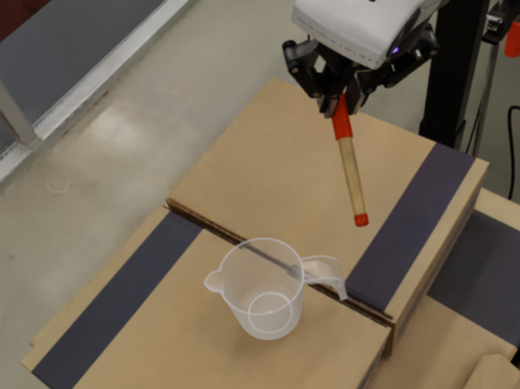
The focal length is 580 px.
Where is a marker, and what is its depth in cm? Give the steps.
Location: (360, 219)
Opposite edges: (344, 137), (362, 226)
Size in pixels = sqrt((362 - 344)**2 + (226 - 137)**2) = 91 px
Physical size ~ 8.4 cm
Depth = focal length * physical size / size in pixels = 580 * 8.4 / 91 = 53.5 cm
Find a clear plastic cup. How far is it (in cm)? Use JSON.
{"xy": [270, 282], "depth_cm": 63.5}
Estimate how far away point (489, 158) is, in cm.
155.4
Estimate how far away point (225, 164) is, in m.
0.75
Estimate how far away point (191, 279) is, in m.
0.66
